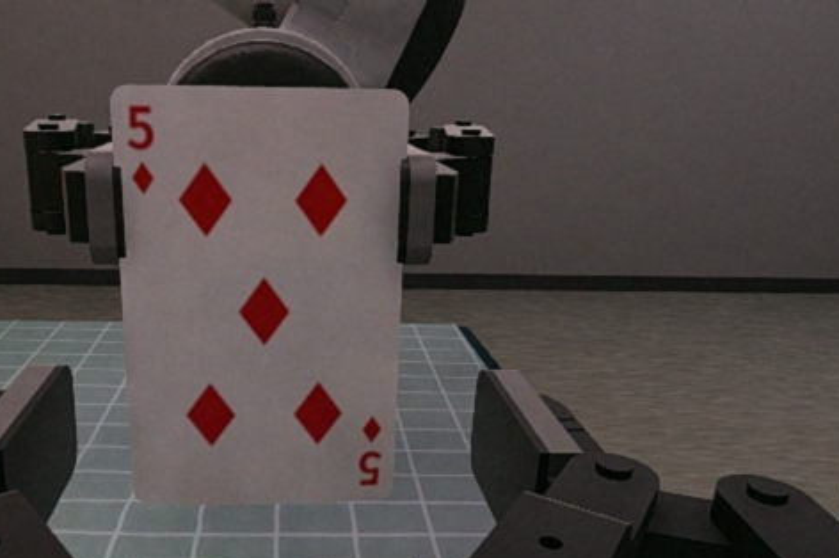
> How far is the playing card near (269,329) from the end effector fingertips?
0.6 inches
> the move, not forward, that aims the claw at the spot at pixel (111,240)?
1.2 inches to the left and 1.3 inches up
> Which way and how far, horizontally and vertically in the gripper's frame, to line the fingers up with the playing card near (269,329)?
0.1 inches to the left and 0.6 inches up
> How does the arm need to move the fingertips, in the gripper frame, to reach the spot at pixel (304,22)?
0.5 inches to the right, 3.3 inches up and 9.4 inches forward
